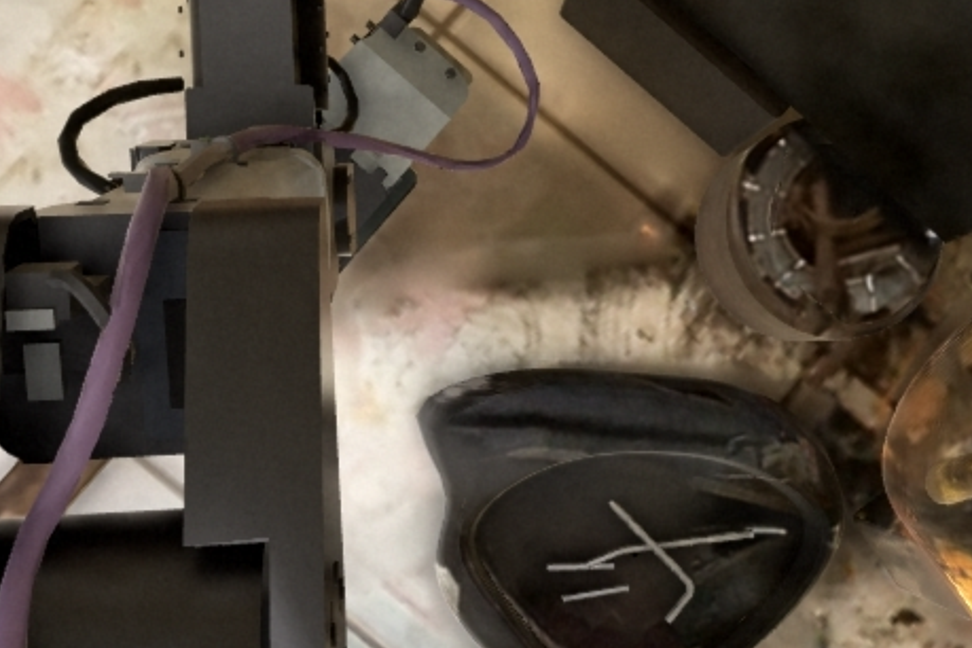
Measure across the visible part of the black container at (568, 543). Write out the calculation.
True size ≈ 23.2 cm
Opposite edges: (434, 562), (844, 510)
Size in the image = √((844 − 434)² + (562 − 510)²) = 413 px
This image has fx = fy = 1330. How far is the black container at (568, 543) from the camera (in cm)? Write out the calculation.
Distance from the camera = focal length × true size ÷ size in the image = 1330 × 23.2 ÷ 413 = 74.7 cm
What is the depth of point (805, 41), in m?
0.622
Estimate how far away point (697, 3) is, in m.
0.661
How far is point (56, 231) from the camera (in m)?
0.286
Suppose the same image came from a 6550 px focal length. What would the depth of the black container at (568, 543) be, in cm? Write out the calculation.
Distance from the camera = focal length × true size ÷ size in the image = 6550 × 23.2 ÷ 413 = 367.9 cm
